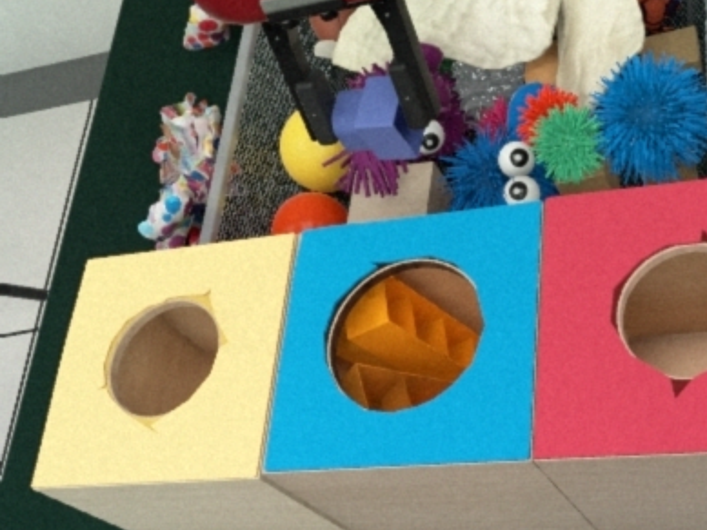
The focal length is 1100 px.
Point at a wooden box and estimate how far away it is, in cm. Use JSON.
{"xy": [698, 327], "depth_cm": 60.7}
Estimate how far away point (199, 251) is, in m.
0.57
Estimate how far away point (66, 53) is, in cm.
194.5
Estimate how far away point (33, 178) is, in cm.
201.1
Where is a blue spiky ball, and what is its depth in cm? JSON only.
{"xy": [667, 120], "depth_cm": 60.0}
